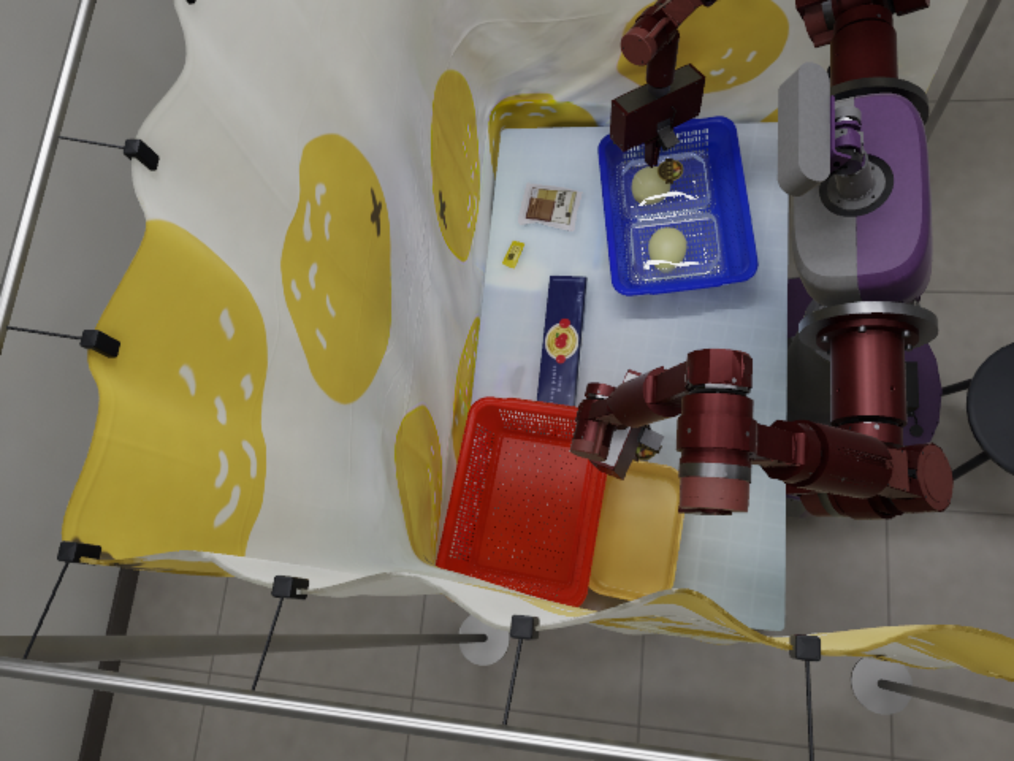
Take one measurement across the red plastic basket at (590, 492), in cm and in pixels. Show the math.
True size ≈ 27.1 cm
Opposite edges: (453, 480), (600, 512)
Size in the image = √((600 - 453)² + (512 - 480)²) = 150 px
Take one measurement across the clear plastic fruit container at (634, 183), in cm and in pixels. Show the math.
True size ≈ 18.6 cm
Opposite edges: (618, 192), (712, 180)
Size in the image = √((712 - 618)² + (192 - 180)²) = 95 px
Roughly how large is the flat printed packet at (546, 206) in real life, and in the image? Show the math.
True size ≈ 12.0 cm
Opposite edges: (521, 203), (577, 210)
Size in the image = √((577 - 521)² + (210 - 203)²) = 56 px
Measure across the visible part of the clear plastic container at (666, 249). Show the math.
True size ≈ 18.8 cm
Opposite edges: (625, 254), (723, 243)
Size in the image = √((723 - 625)² + (254 - 243)²) = 99 px
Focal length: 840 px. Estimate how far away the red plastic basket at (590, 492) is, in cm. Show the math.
Depth = focal length · true size / size in the image = 840 · 27.1 / 150 = 151.8 cm
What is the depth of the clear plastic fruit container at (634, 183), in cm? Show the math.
Depth = focal length · true size / size in the image = 840 · 18.6 / 95 = 164.5 cm
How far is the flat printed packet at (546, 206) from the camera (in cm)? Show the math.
Depth = focal length · true size / size in the image = 840 · 12.0 / 56 = 180.0 cm
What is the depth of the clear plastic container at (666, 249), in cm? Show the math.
Depth = focal length · true size / size in the image = 840 · 18.8 / 99 = 159.5 cm
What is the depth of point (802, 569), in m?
2.160
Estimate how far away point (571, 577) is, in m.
1.535
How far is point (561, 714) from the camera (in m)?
2.169
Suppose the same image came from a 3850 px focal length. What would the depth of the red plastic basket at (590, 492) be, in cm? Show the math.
Depth = focal length · true size / size in the image = 3850 · 27.1 / 150 = 695.6 cm
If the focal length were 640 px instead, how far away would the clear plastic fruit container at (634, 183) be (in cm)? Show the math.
Depth = focal length · true size / size in the image = 640 · 18.6 / 95 = 125.3 cm
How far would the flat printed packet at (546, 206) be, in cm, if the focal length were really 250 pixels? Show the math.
Depth = focal length · true size / size in the image = 250 · 12.0 / 56 = 53.6 cm
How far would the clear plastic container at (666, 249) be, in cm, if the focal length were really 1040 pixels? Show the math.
Depth = focal length · true size / size in the image = 1040 · 18.8 / 99 = 197.5 cm
